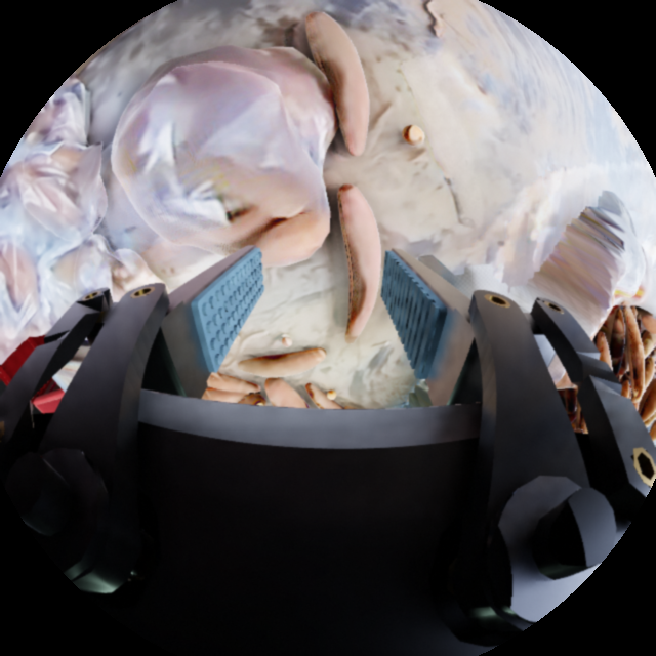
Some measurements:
The depth at the thin sweet potato at <321, 398> is 0.325m.
The spot at <138, 274> is at a depth of 0.193m.
The spot at <431, 148> sits 0.146m from the camera.
The depth of the spot at <384, 335> is 0.269m.
Judging by eye, the spot at <192, 341> is 0.054m from the camera.
